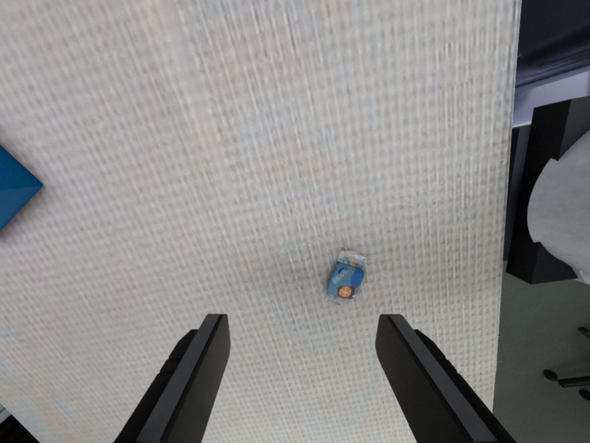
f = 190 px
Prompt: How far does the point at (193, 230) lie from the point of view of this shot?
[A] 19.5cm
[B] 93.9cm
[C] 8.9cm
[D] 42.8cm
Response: A

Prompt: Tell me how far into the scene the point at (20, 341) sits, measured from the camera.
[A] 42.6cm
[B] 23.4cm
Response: B

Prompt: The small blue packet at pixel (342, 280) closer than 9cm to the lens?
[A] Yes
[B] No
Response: B

